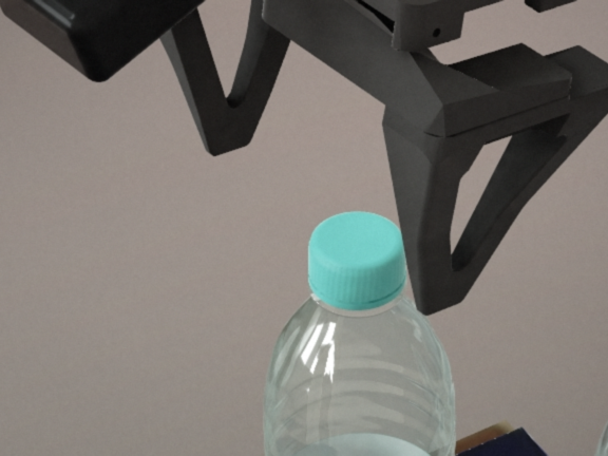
1. Estimate the distance between the camera and the point at (181, 38). I need it in feet. Tell me briefly.
2.5 feet from the camera.
2. Can you tell how far the point at (219, 21) is from the camera? I need it in feet. Tell me briefly.
8.7 feet, roughly.
3. Estimate the distance between the camera and the point at (460, 58). I need it in feet. Tell me briefly.
8.5 feet from the camera.
4. What's the camera's distance to the point at (173, 196)? I need it in feet. Answer in a sentence.
The camera is 8.0 feet from the point at (173, 196).
5. What distance separates the point at (0, 38) from the camera? I need it in feet. Tell me briefly.
Estimated at 8.7 feet.
6. camera to the point at (600, 289) distance pls
I need it in feet. Answer in a sentence.
I'd estimate 7.7 feet.
7. The point at (215, 186) is how far from the camera? I need it in feet. Answer in a sentence.
The depth is 8.1 feet.
